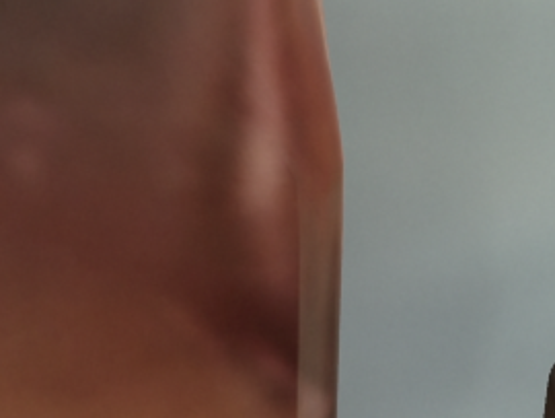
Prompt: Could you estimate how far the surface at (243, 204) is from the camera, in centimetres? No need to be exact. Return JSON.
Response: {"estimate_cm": 9}

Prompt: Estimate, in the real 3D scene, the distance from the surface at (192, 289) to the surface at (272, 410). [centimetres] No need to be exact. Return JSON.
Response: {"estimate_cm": 1}

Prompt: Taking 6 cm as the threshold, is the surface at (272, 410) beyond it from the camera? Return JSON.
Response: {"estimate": true}

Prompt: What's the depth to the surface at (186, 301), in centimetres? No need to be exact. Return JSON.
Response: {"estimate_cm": 10}

